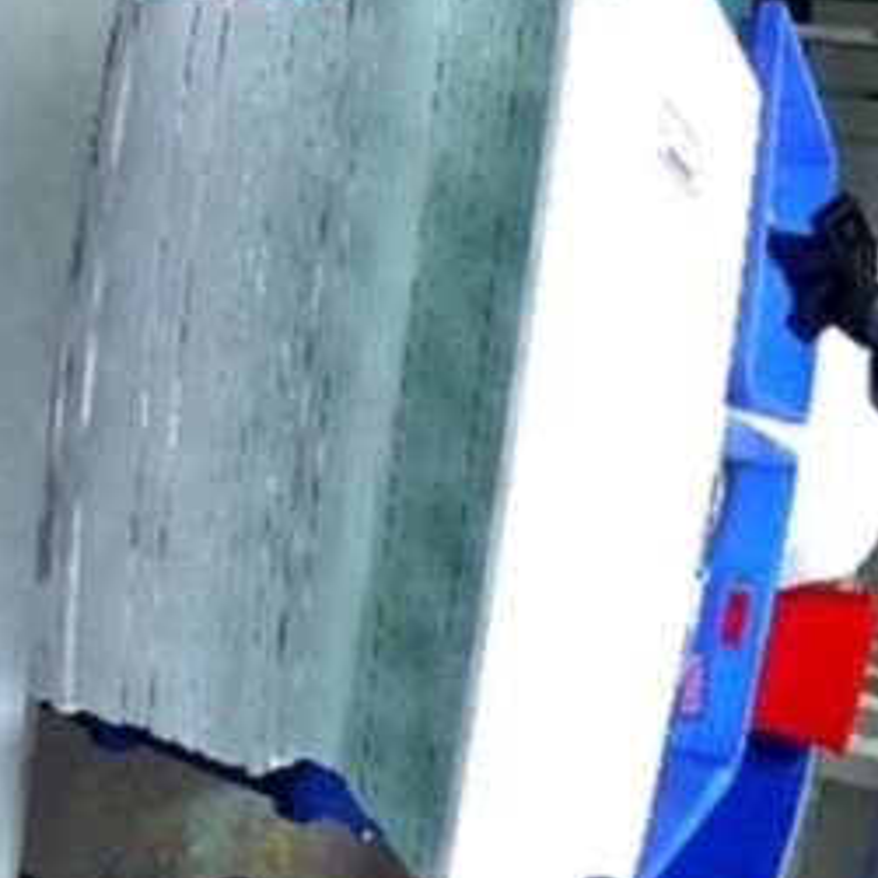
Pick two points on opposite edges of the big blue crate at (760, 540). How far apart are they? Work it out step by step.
Actual size ≈ 43.8 cm
Edges: (678, 852), (766, 434)
Apparent size = √((766 - 678)² + (852 - 434)²) = 427 px
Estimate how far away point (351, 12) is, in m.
0.178
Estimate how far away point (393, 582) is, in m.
0.176
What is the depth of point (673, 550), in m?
0.198
